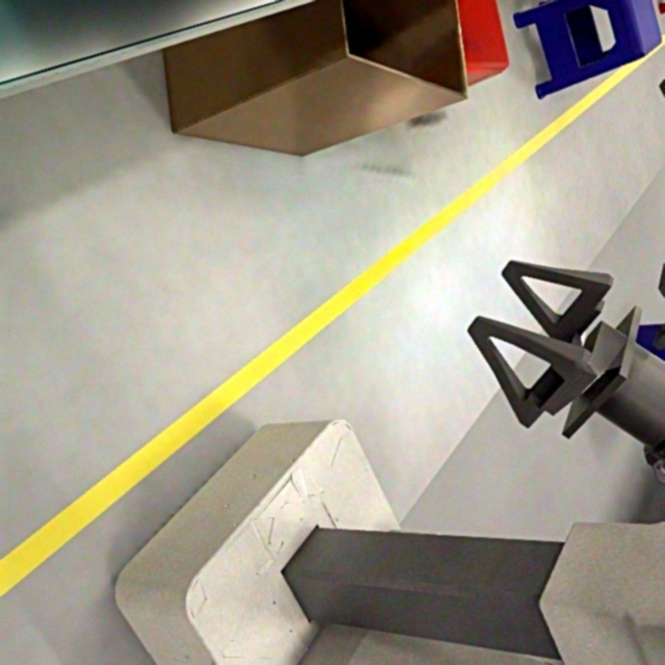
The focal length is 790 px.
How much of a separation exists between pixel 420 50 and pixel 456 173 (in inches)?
32.34

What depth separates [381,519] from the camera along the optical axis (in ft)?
5.228

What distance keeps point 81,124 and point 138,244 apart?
24.0 centimetres

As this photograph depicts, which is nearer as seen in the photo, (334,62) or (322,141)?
(334,62)

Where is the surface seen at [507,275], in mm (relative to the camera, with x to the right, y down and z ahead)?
(137, -44, 620)

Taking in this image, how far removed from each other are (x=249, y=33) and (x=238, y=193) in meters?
0.377

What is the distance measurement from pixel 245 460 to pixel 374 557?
34.6 centimetres

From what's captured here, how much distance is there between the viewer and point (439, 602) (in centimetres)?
117.5

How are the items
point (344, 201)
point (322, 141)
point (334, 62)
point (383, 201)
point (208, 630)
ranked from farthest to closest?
point (383, 201), point (344, 201), point (322, 141), point (334, 62), point (208, 630)

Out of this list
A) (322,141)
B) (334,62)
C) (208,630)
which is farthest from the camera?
(322,141)

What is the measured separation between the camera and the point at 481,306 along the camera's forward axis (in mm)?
2497

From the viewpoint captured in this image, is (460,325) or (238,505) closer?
(238,505)

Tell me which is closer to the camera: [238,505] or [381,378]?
[238,505]

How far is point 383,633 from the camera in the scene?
1360 mm

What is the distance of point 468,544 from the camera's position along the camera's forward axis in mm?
1220

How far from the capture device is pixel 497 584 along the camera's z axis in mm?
1117

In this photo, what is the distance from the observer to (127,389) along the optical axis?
1.461m

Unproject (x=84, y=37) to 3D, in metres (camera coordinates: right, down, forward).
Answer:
(-0.163, -0.194, 0.521)

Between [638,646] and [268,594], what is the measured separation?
2.001 feet

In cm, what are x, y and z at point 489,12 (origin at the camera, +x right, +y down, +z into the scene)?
(37.3, -75.7, 187.8)

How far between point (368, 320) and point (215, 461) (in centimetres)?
62.2

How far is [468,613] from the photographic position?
1.153 m

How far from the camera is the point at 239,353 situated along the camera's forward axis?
5.528ft
